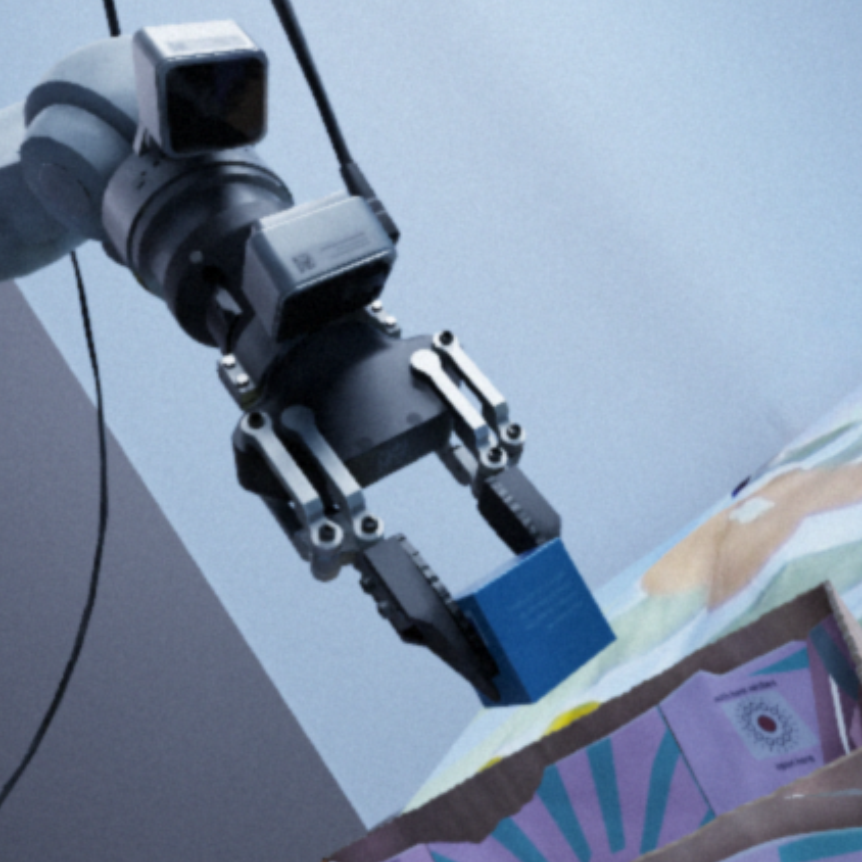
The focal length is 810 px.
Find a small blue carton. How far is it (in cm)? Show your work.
Pixel: (530, 652)
Edges: (492, 571), (557, 684)
Apparent size = √((557 − 492)² + (684 − 571)²) = 130 px
Real size ≈ 3.9 cm
Depth = focal length × real size ÷ apparent size = 810 × 3.9 ÷ 130 = 24.3 cm
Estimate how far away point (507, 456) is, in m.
0.30
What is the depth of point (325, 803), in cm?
167.3
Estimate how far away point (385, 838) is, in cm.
44.4
